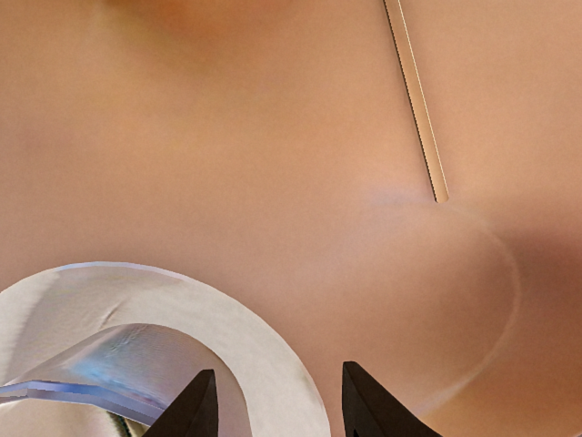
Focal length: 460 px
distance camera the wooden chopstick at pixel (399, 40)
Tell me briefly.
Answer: That's 170 mm.
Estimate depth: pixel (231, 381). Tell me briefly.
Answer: About 199 mm.
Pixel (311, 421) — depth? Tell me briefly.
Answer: Pixel (311, 421) sits about 192 mm away.
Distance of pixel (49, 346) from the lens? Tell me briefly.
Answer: Somewhere near 214 mm.
